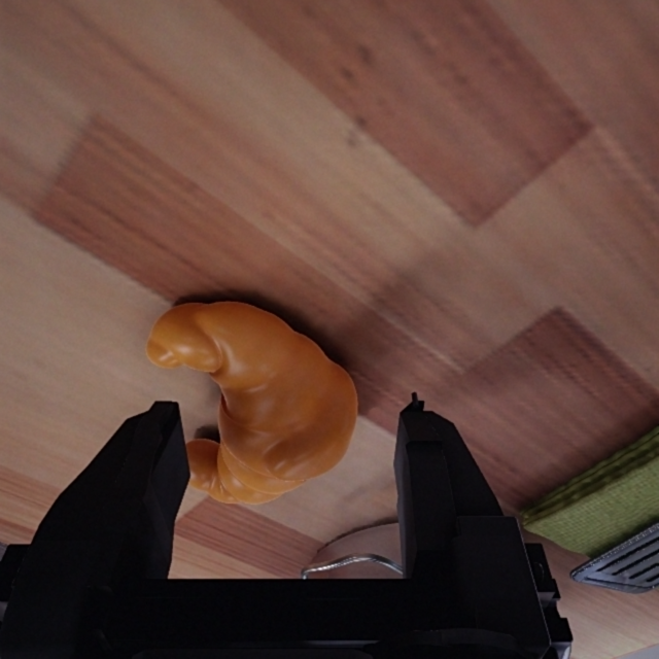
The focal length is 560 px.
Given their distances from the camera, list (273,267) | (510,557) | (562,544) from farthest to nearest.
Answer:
(562,544) → (273,267) → (510,557)

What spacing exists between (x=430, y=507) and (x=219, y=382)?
0.056 meters

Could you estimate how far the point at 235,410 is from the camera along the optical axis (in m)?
0.133

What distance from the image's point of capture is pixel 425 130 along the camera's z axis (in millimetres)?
106

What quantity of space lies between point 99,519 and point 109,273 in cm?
5.5

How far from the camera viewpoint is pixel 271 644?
9.5 centimetres

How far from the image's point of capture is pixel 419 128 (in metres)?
0.106

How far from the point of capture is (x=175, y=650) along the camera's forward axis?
0.210 feet

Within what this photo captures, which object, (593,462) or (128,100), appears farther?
(593,462)

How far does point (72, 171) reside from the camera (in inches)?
4.42

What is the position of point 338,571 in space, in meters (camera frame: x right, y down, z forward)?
(0.003, 0.080, 0.186)

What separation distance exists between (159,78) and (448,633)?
0.334ft

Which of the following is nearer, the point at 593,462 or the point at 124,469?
the point at 124,469

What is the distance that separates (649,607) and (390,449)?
15.3 cm

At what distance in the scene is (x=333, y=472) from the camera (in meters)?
0.175

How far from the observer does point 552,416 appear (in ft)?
0.518

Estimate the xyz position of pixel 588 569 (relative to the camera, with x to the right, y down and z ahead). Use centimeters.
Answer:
(8.5, 7.9, 18.5)
